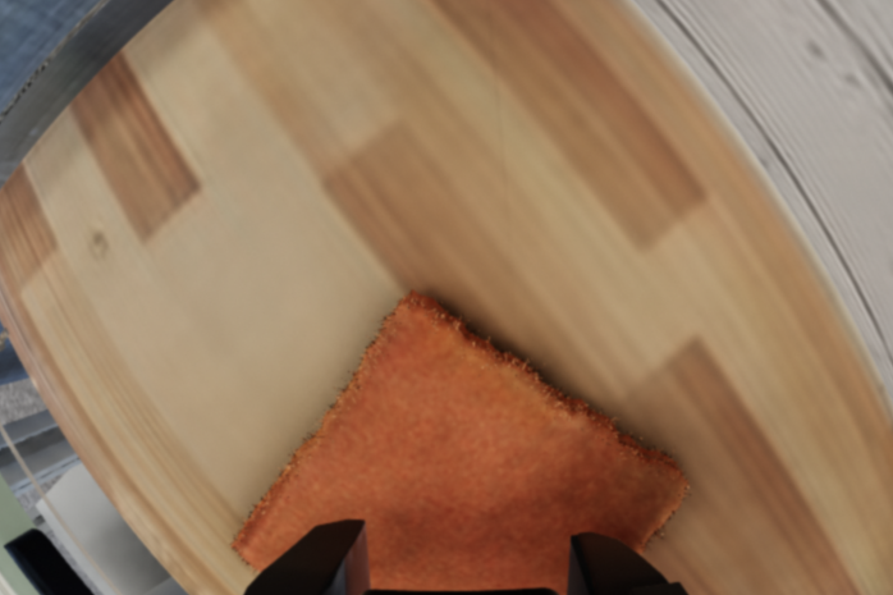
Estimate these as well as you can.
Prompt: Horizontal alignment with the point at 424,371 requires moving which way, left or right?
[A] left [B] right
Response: A

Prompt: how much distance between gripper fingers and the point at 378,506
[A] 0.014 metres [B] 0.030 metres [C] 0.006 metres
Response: B

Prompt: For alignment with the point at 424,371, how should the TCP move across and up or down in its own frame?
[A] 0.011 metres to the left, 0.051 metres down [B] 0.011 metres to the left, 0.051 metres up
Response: B

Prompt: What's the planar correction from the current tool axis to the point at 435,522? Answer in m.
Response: 0.008 metres to the left, 0.006 metres up.

